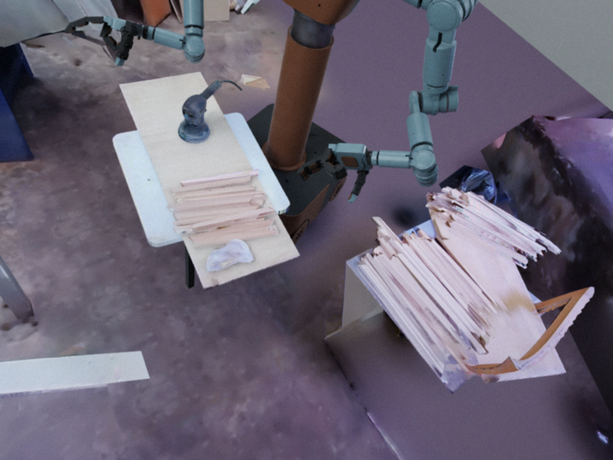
Can you tell how far the spot at pixel (358, 154) is from the camera? Answer: Around 137 cm.
please estimate depth for the spot at pixel (299, 236) Answer: That's 213 cm.
Camera distance of the wooden strip at pixel (416, 268)? Answer: Approximately 154 cm.
Estimate the camera's range to the box at pixel (358, 293). Answer: Close to 171 cm.
In this picture, how far from the camera is the spot at pixel (207, 202)? Answer: 162 cm, roughly.
the spot at pixel (316, 140) vs the power sander at pixel (191, 112), which is further away Answer: That's the spot at pixel (316, 140).
Tell me how far into the scene the spot at pixel (134, 120) sits, measured from the camera. Answer: Depth: 180 cm.
